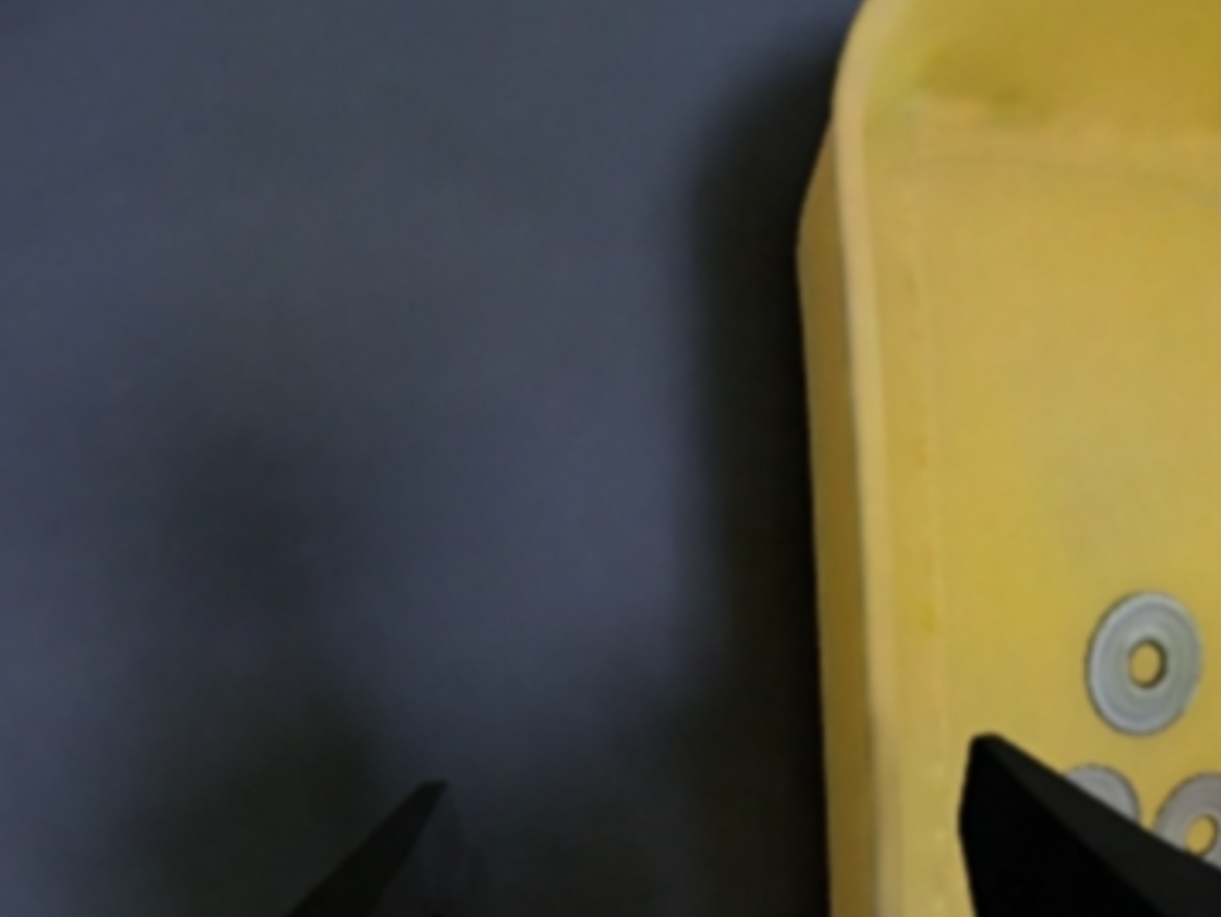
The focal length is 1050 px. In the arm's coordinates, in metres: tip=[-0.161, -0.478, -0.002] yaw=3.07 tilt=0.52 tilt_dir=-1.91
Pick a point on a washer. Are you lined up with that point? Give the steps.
Washer: at (1130, 713)
Where the gripper would land: (622, 693)
Error right in the image: about 0.110 m
Error up in the image: about -0.013 m
Image right, in the arm's axes = (cos(yaw), sin(yaw)) = (cos(3.07), sin(3.07)) = (-0.997, 0.072)
Image up, in the arm's axes = (-sin(yaw), cos(yaw)) = (-0.072, -0.997)
Move = error right * image right + error up * image up = 0.110 * (-0.997, 0.072) + (-0.013) * (-0.072, -0.997) = (-0.109, 0.021) m
Target = tip + move = (-0.161, -0.478) + (-0.109, 0.021) = (-0.270, -0.457) m
Distance to move = sqrt((-0.109)^2 + 0.021^2) = 0.111 m
Lined up (within 0.02 m)? 0.111 >= 0.02, so no
